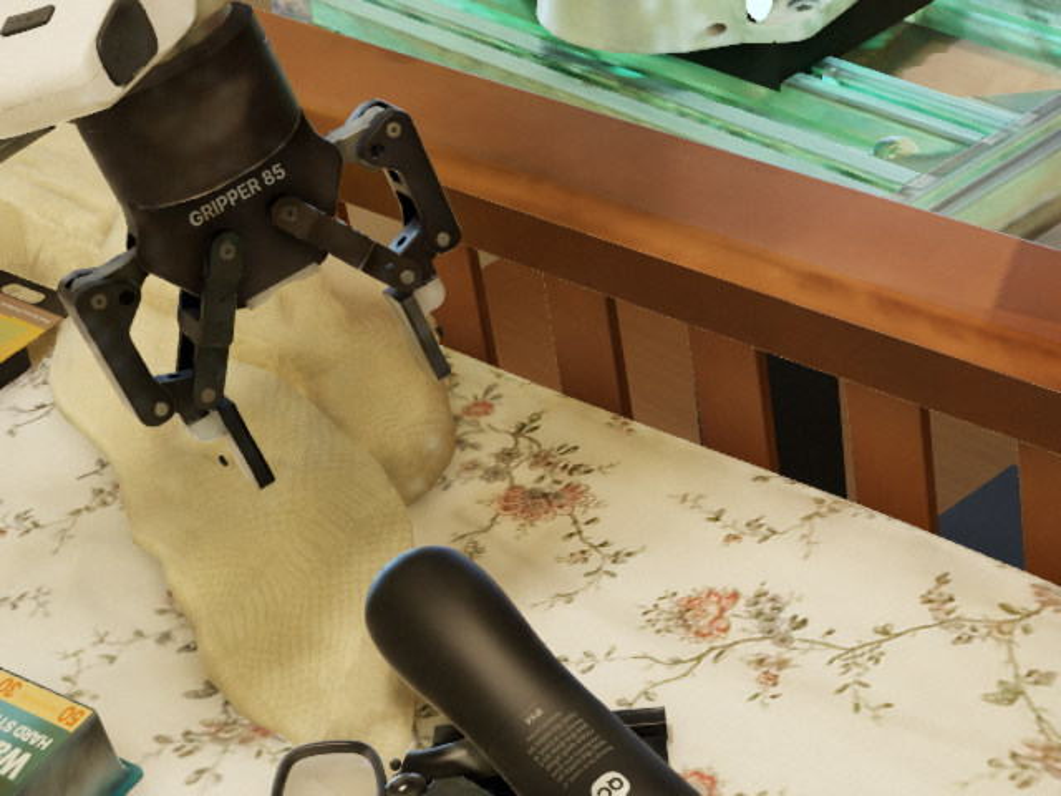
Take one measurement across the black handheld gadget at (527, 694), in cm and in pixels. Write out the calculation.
True size ≈ 4.4 cm
Opposite edges: (474, 746), (560, 663)
Size in pixels = √((560 - 474)² + (746 - 663)²) = 120 px
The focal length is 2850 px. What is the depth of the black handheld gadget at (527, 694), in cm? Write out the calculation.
Distance from the camera = focal length × true size / size in pixels = 2850 × 4.4 / 120 = 104.5 cm
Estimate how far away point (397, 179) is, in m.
1.061
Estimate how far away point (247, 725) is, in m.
1.152
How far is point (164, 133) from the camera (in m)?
0.982
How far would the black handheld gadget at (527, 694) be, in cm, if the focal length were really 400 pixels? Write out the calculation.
Distance from the camera = focal length × true size / size in pixels = 400 × 4.4 / 120 = 14.7 cm
